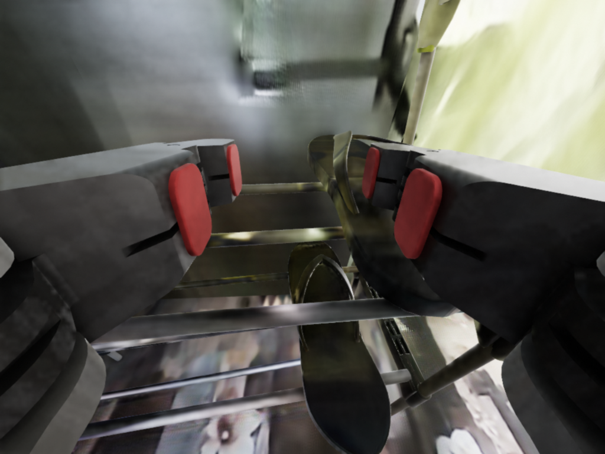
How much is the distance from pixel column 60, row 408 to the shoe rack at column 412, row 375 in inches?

11.9 inches

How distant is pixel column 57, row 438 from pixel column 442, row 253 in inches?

3.8 inches

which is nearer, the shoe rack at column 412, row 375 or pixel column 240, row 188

Pixel column 240, row 188

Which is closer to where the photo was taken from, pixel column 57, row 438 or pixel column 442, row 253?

Pixel column 57, row 438

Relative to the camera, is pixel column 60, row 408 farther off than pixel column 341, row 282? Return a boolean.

False

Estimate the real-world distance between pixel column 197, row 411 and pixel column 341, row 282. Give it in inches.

9.0 inches

